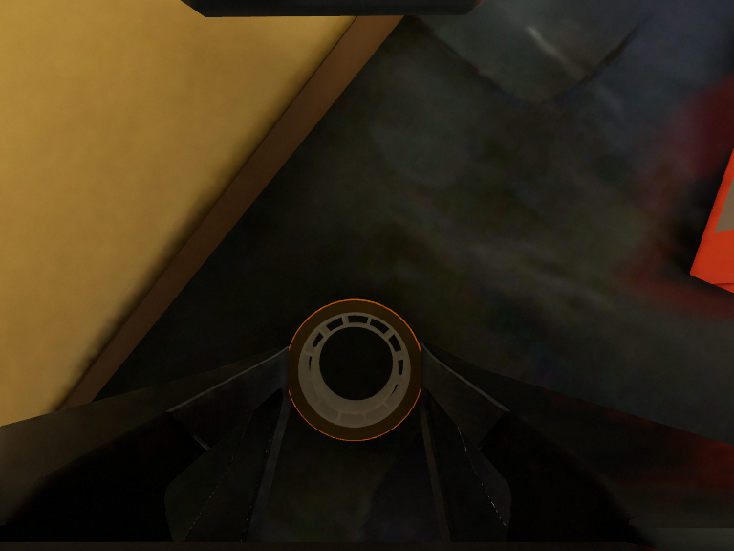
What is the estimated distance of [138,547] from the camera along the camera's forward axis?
22mm

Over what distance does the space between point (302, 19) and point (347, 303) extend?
0.089m

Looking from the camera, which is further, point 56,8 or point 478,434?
point 56,8

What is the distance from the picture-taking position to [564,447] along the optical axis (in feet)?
0.106

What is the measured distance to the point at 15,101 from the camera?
9.7 centimetres

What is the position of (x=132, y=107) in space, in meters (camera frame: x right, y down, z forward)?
(-0.072, -0.051, 0.097)

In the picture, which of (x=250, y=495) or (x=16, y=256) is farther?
(x=16, y=256)

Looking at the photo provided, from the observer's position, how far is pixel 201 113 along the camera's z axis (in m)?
0.097

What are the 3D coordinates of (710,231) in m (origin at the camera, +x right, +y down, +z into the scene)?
(0.123, -0.016, 0.113)

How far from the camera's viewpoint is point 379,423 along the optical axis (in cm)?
9.5

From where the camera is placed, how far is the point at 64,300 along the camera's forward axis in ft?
0.319

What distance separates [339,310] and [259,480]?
4.8 centimetres

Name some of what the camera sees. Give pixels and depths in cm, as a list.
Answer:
- tape roll (381, 420): 9.5 cm

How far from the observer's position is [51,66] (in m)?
0.097

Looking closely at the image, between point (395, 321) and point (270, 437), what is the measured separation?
0.153 ft

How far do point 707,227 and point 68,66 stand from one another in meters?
0.221

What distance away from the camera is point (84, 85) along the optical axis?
9.7 cm

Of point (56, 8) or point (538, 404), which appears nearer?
point (538, 404)
